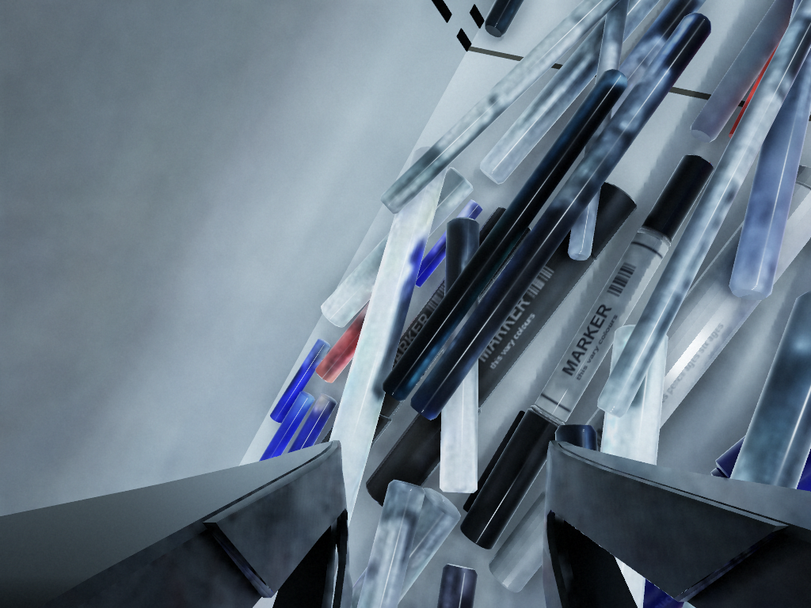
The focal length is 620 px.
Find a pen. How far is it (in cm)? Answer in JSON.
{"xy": [588, 108], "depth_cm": 19.3}
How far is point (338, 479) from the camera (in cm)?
8.6
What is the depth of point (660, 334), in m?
0.158
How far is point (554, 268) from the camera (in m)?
0.199
